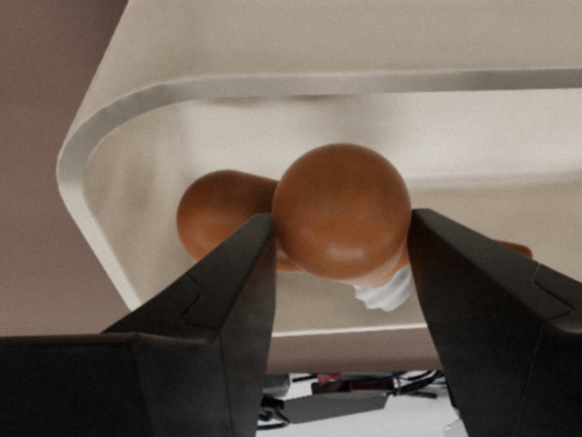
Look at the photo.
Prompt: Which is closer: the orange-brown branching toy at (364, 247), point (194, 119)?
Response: The orange-brown branching toy at (364, 247).

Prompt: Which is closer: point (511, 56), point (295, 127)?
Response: Point (511, 56).

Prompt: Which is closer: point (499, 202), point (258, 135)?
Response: Point (258, 135).

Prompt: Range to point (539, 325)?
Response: Roughly 6.1 cm.

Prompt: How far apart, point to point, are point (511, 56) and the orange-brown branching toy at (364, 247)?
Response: Roughly 4.1 cm.

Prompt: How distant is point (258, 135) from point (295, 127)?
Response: Roughly 1.3 cm.

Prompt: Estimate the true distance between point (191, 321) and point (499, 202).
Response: Roughly 16.8 cm.

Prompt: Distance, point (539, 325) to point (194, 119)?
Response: Roughly 12.8 cm.

